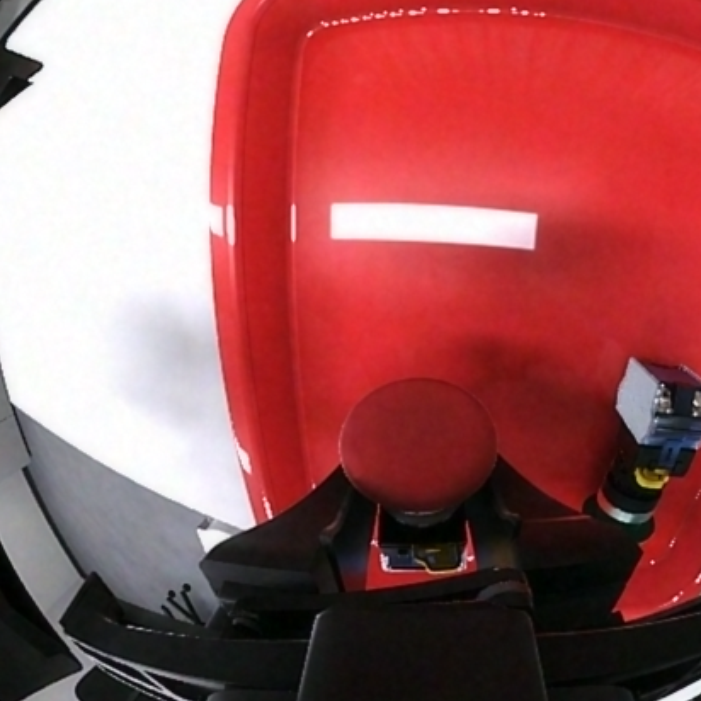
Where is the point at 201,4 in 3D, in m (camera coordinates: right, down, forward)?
(-0.099, -0.196, 0.142)

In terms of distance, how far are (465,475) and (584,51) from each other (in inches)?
6.24

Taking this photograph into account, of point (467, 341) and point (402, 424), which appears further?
point (467, 341)

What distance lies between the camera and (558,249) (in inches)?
4.82

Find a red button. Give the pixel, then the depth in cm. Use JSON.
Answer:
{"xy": [395, 433], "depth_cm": 8.4}

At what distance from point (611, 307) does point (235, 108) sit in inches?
6.59

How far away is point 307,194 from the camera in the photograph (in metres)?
0.15

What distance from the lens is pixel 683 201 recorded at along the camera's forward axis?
3.78 inches

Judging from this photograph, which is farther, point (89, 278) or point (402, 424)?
point (89, 278)

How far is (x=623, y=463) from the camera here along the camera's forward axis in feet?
0.38

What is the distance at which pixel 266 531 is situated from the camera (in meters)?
0.07

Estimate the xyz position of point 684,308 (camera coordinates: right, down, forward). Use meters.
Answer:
(0.133, -0.017, 0.107)

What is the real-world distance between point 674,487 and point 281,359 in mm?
205

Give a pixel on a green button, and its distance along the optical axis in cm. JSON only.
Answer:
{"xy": [644, 455], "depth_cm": 10.0}

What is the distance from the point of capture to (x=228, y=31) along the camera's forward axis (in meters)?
0.11

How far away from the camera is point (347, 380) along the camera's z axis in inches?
6.76

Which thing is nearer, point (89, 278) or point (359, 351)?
point (359, 351)

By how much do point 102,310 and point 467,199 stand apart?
0.25 meters

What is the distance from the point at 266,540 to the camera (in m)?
0.06
